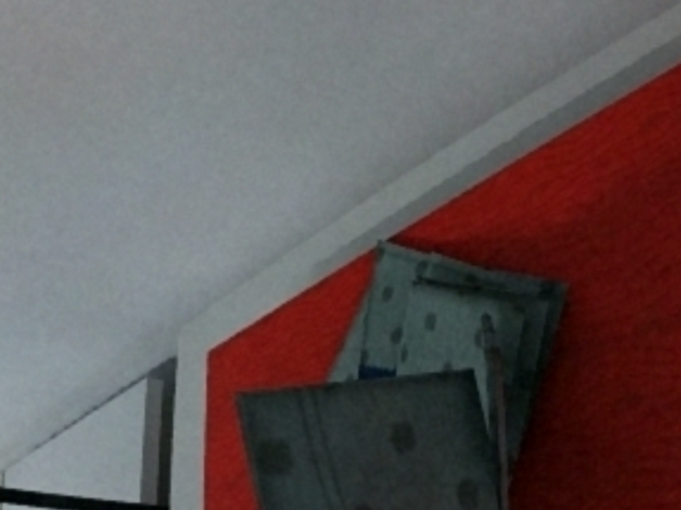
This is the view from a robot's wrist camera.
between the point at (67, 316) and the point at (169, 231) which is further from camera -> The point at (67, 316)
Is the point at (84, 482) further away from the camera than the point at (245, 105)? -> Yes
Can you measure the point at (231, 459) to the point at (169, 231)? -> Around 22.4 centimeters
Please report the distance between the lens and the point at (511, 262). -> Around 29.3 centimeters
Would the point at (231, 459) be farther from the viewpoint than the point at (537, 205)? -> Yes
